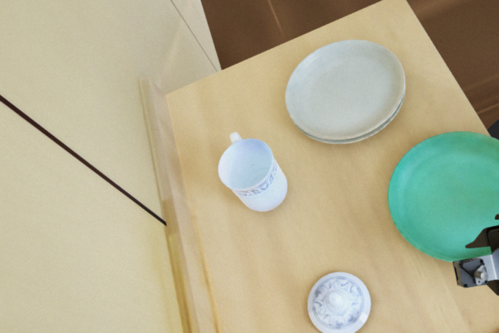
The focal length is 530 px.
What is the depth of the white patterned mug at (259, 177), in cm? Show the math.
Actual span ≈ 11.7 cm
Edge pixels: (228, 147), (283, 200)
Apparent span = √((283 − 228)² + (200 − 147)²) = 76 px
Depth = focal length × actual span / apparent span = 530 × 11.7 / 76 = 81.6 cm
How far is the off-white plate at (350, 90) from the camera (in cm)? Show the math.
Actual span ≈ 19.7 cm
Edge pixels: (285, 89), (404, 89)
Apparent span = 404 − 285 = 119 px
Depth = focal length × actual span / apparent span = 530 × 19.7 / 119 = 87.7 cm
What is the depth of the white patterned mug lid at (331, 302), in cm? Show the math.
Actual span ≈ 8.8 cm
Edge pixels: (307, 302), (370, 302)
Apparent span = 370 − 307 = 63 px
Depth = focal length × actual span / apparent span = 530 × 8.8 / 63 = 74.0 cm
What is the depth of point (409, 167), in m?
0.783
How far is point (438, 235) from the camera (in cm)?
73.3
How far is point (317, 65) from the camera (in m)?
0.912
